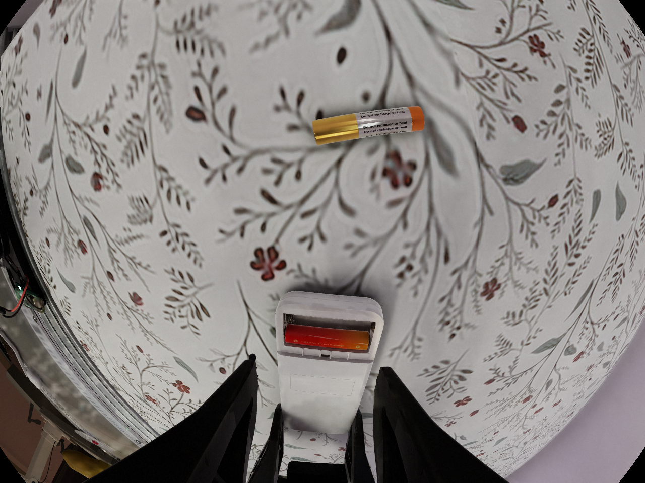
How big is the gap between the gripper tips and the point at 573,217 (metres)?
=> 0.171
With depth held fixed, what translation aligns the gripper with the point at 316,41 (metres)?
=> left 0.003 / up 0.123
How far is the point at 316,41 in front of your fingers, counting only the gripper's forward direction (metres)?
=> 0.052
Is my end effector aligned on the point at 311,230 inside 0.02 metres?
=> No
